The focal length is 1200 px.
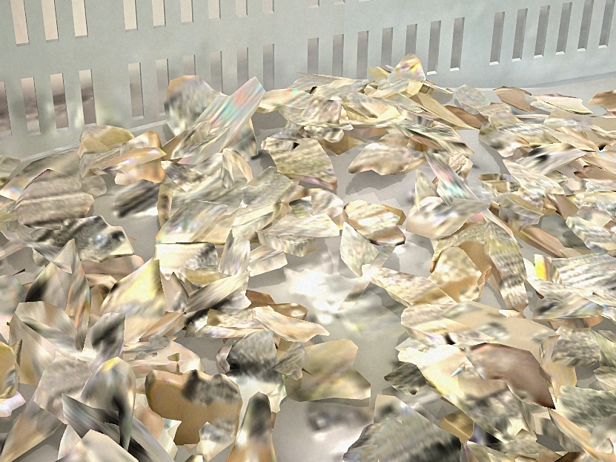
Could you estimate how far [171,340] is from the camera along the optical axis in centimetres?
38.9

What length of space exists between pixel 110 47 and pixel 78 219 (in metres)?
0.10

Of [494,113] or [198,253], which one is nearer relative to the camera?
[198,253]

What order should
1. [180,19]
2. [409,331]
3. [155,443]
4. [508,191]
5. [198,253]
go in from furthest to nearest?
[180,19]
[508,191]
[198,253]
[409,331]
[155,443]

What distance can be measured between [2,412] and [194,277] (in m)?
0.08

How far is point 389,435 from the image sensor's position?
0.35m

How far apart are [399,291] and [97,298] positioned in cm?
10.2

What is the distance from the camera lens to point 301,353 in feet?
1.24

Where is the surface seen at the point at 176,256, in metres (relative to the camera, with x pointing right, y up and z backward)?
(-0.045, -0.009, -0.410)

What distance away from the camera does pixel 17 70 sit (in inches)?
19.31

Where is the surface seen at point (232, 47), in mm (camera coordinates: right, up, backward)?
(-33, 79, -519)

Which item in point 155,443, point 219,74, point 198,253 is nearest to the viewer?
point 155,443

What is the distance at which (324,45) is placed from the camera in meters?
0.53

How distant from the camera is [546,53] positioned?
580mm

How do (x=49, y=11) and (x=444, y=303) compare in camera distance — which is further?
(x=49, y=11)

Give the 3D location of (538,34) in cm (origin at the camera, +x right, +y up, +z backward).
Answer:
(12.4, 10.5, -64.5)

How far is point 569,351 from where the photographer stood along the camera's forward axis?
38.1 cm

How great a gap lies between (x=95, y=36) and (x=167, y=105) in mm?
41

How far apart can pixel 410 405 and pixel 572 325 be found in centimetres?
6.3

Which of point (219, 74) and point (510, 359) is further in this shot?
point (219, 74)

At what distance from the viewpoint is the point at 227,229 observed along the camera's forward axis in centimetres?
42.4

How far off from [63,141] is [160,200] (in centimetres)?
9.2

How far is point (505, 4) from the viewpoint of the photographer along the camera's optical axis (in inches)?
21.91
